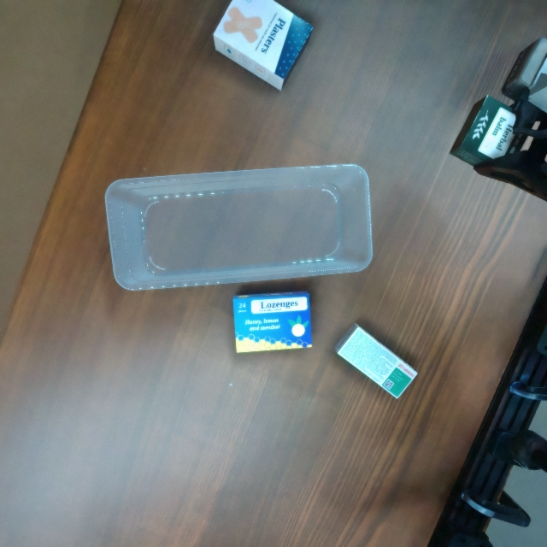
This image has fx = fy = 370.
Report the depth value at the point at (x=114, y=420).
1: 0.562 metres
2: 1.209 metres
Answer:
1
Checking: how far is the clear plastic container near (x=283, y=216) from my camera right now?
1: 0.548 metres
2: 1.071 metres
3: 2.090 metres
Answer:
1
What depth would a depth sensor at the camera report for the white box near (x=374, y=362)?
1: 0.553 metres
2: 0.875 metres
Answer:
1
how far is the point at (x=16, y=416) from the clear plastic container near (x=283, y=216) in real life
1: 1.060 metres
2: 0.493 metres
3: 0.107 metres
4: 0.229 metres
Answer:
2
